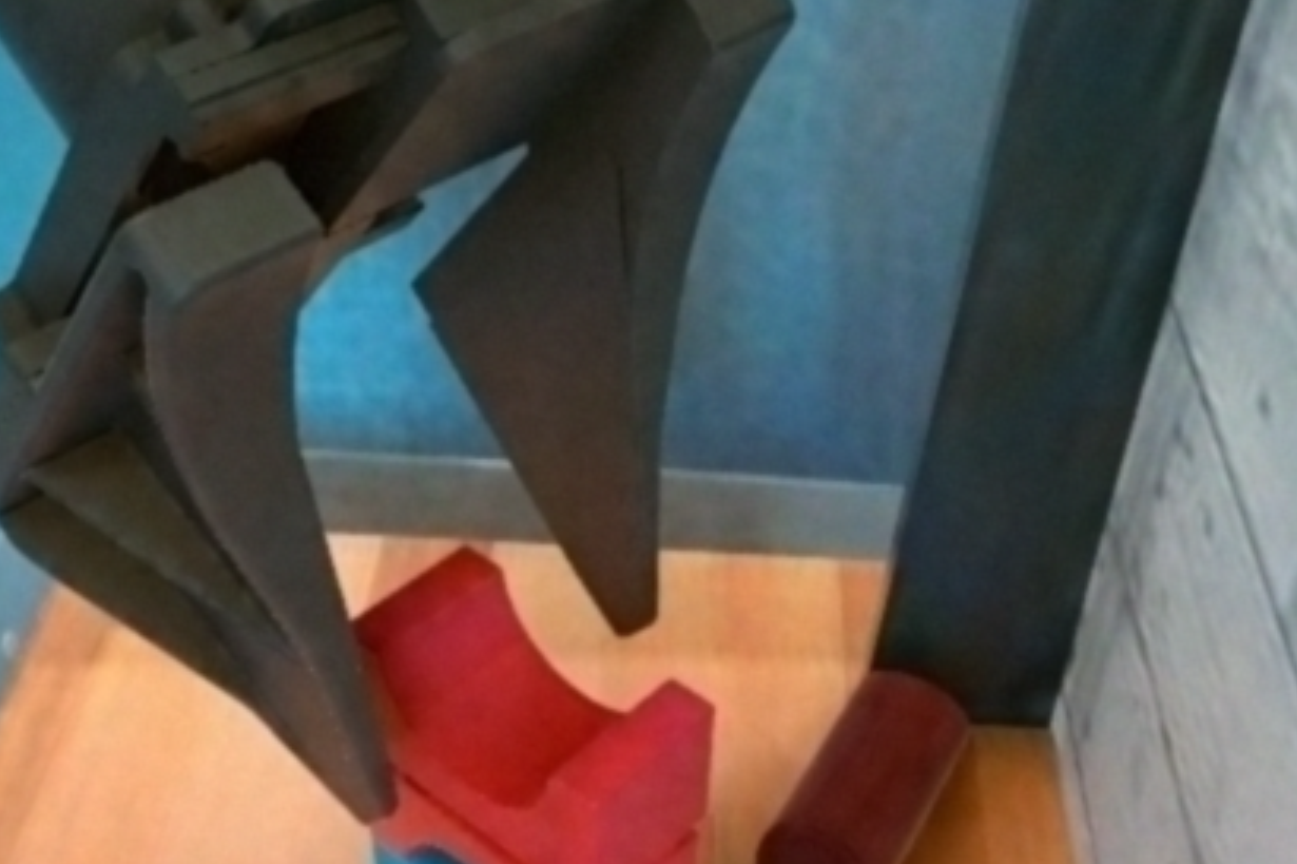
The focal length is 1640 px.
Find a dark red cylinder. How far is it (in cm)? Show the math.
Pixel: (906, 767)
Opposite edges: (804, 770), (916, 835)
Apparent size = √((916 − 804)² + (835 − 770)²) = 129 px
Physical size ≈ 2.7 cm
Depth = focal length × physical size / apparent size = 1640 × 2.7 / 129 = 34.3 cm
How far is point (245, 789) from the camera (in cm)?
36.6
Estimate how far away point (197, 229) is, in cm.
18.0
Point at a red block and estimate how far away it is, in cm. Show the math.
Pixel: (517, 773)
Opposite edges: (376, 602), (686, 834)
Apparent size = √((686 − 376)² + (834 − 602)²) = 387 px
Physical size ≈ 6.7 cm
Depth = focal length × physical size / apparent size = 1640 × 6.7 / 387 = 28.4 cm
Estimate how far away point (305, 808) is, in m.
0.363
